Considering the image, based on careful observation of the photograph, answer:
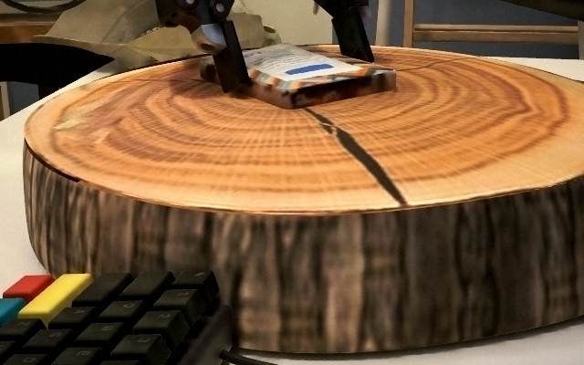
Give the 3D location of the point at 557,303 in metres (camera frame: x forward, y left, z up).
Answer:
(0.396, -0.117, -0.053)

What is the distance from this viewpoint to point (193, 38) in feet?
1.70

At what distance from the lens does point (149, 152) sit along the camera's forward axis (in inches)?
17.10

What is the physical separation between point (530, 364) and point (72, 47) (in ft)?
3.44

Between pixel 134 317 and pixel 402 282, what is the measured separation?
110 mm

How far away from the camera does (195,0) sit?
501 millimetres

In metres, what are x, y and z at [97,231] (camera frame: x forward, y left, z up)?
(0.405, 0.088, -0.022)

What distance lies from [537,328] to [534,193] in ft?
0.20

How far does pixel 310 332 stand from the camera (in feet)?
1.22

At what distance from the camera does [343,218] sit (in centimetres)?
36.5

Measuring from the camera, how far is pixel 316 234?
14.36 inches

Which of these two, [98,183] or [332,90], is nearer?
[98,183]

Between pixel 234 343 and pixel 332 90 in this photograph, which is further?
pixel 332 90

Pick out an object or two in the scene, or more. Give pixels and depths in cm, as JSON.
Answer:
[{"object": "flat sachet", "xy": [280, 61], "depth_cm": 54.2}, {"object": "patterned small case", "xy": [383, 81], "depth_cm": 52.0}, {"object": "wood slice", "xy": [489, 252], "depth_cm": 38.0}]

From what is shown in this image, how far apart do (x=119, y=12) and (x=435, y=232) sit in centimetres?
70.1

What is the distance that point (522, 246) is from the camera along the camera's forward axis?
385 millimetres

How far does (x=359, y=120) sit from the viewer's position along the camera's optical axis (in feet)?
1.53

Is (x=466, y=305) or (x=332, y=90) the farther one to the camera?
(x=332, y=90)
